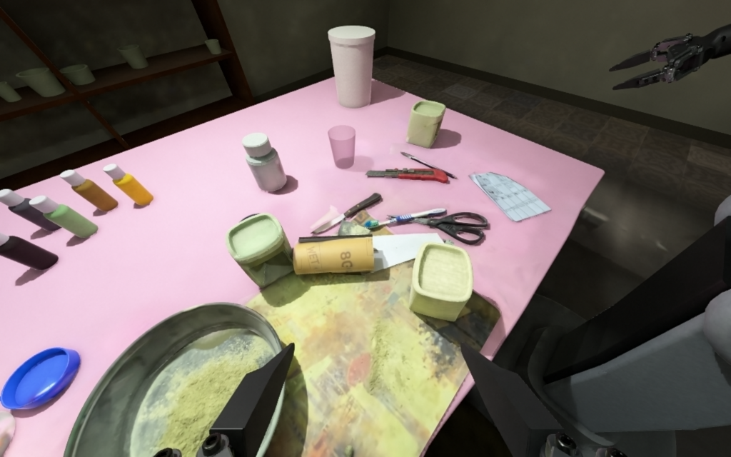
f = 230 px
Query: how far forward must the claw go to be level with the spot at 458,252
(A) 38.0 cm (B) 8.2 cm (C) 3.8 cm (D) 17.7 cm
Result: (D)
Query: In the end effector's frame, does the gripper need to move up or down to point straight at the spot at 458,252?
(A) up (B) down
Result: (A)
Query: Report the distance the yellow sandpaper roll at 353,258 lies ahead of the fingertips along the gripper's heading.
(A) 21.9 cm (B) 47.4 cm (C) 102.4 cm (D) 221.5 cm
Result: (A)
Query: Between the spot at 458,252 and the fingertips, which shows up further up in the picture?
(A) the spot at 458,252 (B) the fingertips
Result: (A)
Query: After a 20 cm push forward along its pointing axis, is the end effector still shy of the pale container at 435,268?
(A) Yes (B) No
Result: (B)
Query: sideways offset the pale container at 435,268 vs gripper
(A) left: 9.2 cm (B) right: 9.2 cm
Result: (B)
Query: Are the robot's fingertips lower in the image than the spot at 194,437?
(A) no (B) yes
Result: (A)
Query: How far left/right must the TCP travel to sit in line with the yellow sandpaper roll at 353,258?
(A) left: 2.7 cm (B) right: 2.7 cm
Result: (A)
